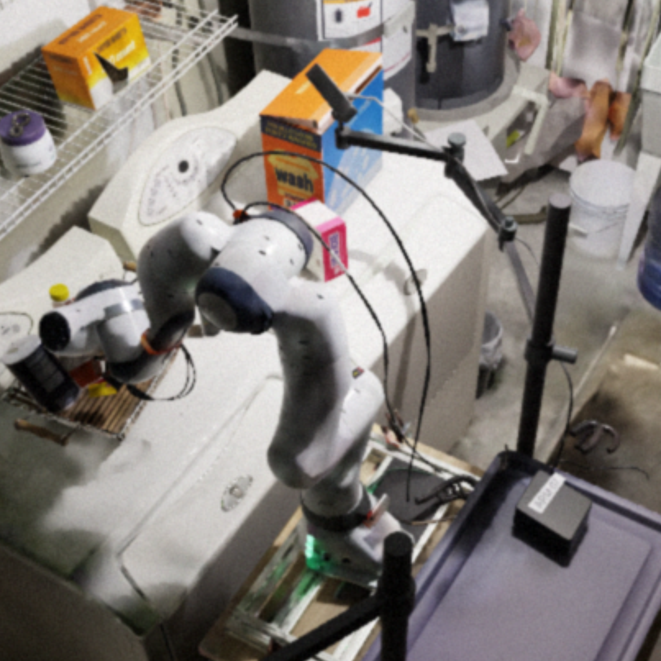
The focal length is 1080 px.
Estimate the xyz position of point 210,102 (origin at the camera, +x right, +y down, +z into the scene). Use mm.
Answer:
(-345, -659, 3217)

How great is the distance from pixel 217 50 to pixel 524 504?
1806 mm

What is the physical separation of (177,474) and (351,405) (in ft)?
1.471

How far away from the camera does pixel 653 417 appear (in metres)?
3.249

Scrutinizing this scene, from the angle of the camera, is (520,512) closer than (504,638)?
No

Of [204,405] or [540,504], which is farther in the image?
[204,405]

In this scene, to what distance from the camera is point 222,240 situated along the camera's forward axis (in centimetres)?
163.2

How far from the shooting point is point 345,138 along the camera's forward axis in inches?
85.65

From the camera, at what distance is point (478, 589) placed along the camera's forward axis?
1.832 meters

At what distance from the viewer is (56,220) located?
275.8 centimetres

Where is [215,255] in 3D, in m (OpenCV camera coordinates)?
(-0.170, -0.111, 1.633)

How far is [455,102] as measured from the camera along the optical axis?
3.592 meters

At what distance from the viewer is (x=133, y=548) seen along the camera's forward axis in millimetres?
1953

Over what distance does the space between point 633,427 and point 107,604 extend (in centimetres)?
188.2

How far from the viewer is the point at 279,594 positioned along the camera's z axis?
2013 mm

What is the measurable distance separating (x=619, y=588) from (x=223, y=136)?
1.412 m

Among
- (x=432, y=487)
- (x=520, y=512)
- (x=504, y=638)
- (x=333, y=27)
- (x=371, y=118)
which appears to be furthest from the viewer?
(x=333, y=27)
